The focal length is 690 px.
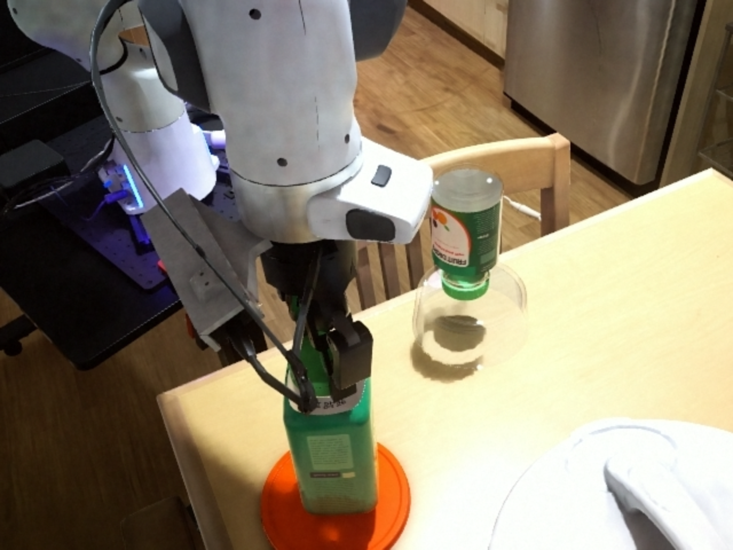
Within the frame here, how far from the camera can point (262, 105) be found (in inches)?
14.90

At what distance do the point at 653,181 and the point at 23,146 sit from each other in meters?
1.818

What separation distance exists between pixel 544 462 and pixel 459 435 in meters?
0.299

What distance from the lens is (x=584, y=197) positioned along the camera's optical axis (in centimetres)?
231.7

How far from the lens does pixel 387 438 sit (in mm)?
788

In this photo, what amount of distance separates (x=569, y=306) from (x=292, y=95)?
0.634 metres

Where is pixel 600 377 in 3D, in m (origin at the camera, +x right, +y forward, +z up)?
(0.279, 0.826, -0.122)

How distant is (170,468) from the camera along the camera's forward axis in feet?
5.524

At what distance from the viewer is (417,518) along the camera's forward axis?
71.5cm

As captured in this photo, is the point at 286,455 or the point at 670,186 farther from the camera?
the point at 670,186

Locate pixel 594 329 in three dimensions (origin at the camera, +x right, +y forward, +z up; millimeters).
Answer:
(290, 881, -69)

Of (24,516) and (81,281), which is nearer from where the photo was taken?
(81,281)

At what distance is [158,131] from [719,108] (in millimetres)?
1738

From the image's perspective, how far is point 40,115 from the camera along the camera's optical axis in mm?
1344

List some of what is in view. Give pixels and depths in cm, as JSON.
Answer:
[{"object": "clear bowl", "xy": [497, 337], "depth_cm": 82.2}, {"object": "small bottle", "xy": [454, 235], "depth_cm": 76.1}]

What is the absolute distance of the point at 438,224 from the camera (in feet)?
2.522

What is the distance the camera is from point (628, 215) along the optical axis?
1036 mm

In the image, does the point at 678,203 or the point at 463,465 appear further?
the point at 678,203
